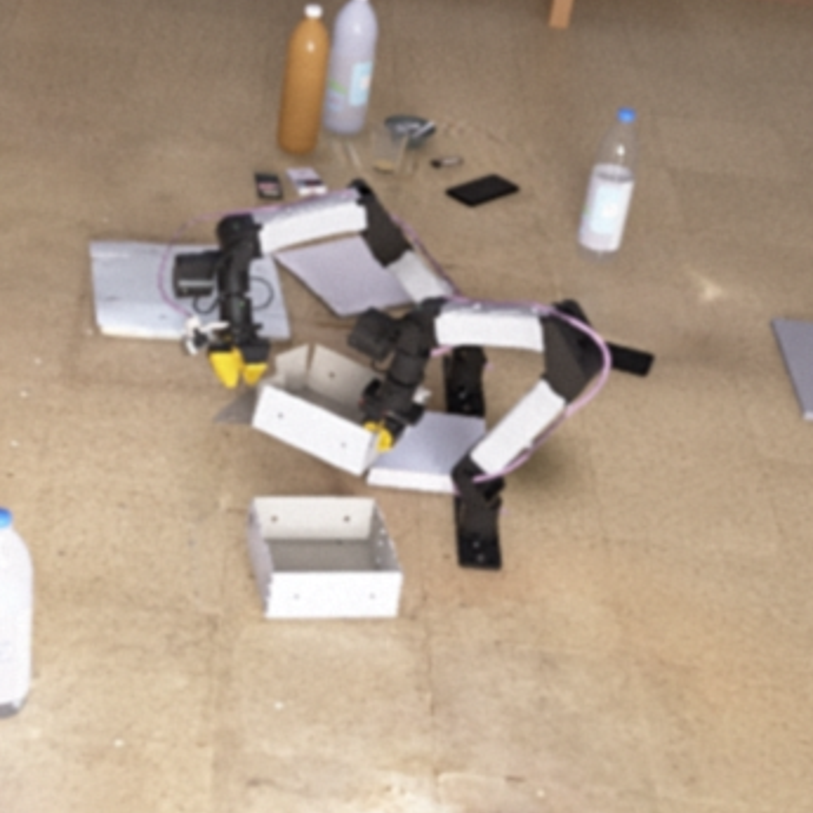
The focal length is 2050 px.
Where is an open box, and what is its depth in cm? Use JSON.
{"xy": [354, 578], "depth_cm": 304.0}
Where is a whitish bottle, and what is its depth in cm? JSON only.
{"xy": [359, 60], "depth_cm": 443.9}
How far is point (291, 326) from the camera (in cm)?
380.0
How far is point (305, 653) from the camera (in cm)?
299.2
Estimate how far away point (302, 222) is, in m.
3.38
